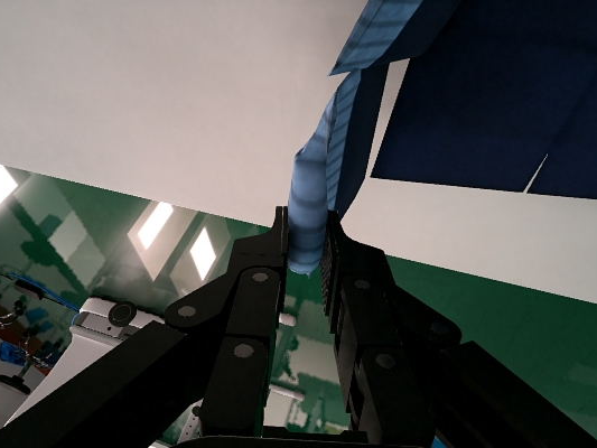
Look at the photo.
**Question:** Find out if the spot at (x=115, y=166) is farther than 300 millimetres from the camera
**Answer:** yes

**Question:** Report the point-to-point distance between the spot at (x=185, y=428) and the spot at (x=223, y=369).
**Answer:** 1996 millimetres

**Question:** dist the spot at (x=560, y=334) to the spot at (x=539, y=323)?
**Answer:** 88 millimetres

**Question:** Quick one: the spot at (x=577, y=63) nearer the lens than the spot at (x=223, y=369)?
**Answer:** no

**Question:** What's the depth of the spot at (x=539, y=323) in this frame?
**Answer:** 1614 millimetres

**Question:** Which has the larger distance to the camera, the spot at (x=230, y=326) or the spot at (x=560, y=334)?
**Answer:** the spot at (x=560, y=334)

